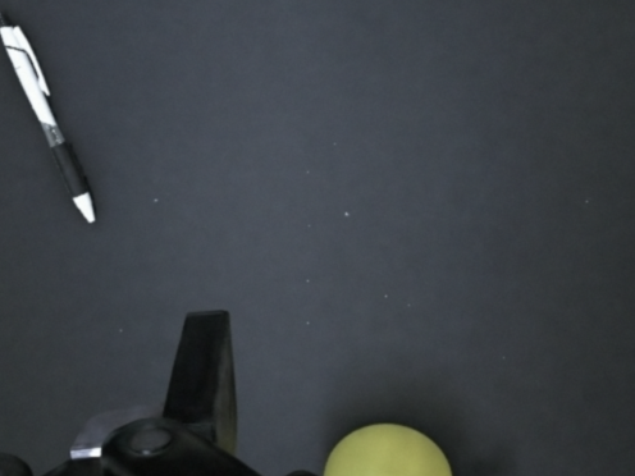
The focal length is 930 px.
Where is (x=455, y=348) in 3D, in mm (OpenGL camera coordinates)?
(89, -71, -600)

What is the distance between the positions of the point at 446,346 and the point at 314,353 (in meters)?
0.086

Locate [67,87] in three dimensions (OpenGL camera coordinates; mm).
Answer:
(-154, 93, -567)

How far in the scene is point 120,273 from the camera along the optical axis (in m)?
0.604

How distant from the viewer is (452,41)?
53.8 cm

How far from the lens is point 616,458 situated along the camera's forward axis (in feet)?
2.020

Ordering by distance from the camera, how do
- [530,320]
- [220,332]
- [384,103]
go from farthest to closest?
[530,320], [384,103], [220,332]

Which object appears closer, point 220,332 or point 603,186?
point 220,332

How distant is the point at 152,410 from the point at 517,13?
0.450m

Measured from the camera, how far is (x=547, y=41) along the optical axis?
20.98 inches

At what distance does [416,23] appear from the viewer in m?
0.536

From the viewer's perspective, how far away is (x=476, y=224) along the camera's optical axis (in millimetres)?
572

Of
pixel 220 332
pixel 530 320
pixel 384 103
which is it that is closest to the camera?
pixel 220 332

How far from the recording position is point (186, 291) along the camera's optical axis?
60.4cm

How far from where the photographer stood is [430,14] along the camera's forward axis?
53.4 cm

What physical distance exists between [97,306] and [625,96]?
35.7 cm

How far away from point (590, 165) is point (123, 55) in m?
0.289

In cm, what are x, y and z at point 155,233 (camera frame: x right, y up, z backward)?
(-10.4, 0.3, -59.3)

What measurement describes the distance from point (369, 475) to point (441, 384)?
0.281 feet

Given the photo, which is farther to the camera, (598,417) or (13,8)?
(598,417)

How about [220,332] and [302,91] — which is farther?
[302,91]

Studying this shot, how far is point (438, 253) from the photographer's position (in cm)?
58.1

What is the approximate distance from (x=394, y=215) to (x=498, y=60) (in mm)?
112
